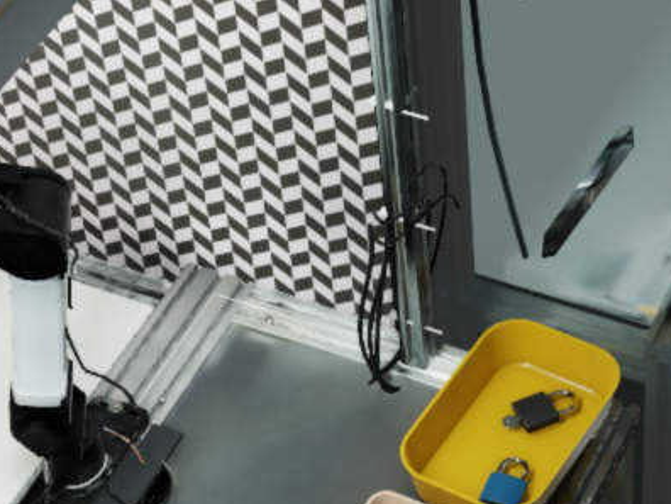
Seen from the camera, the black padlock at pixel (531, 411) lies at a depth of 8.3 ft.
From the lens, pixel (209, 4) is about 8.0 ft away.
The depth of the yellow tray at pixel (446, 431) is 8.3 ft.
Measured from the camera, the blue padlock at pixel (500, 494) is 8.1 ft away.
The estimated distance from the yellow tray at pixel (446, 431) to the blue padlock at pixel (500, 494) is 0.3 ft.
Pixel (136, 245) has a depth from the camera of 9.1 ft.
